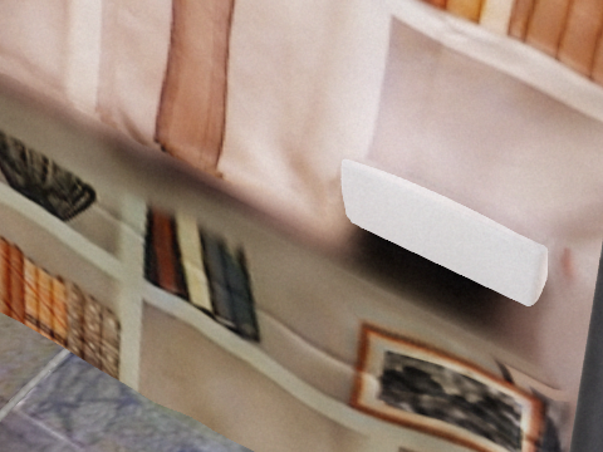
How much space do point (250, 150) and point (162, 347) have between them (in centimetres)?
20.8

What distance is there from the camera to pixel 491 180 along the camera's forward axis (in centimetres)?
88.8

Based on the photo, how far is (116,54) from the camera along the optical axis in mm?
1040

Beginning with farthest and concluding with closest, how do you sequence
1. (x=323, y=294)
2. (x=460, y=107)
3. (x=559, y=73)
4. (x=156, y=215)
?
(x=156, y=215) > (x=323, y=294) > (x=460, y=107) > (x=559, y=73)

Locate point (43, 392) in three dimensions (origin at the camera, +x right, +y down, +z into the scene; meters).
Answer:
(-0.343, 0.221, 2.168)

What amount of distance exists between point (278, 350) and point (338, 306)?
0.252 ft

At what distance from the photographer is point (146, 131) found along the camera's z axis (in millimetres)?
1046

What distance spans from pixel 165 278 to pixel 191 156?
113mm

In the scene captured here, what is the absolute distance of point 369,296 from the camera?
0.994m

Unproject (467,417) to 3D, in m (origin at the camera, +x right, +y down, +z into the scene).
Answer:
(0.104, 0.120, 1.016)

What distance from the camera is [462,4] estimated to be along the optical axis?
848 mm

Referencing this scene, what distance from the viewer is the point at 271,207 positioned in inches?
39.42

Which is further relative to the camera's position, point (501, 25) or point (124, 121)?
point (124, 121)

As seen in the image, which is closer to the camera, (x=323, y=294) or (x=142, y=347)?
(x=323, y=294)

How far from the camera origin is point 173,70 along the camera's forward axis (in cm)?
101.8

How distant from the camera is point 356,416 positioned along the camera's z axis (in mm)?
1052

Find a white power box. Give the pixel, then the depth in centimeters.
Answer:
(406, 219), 93.5 centimeters

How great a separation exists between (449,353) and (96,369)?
1.276 metres
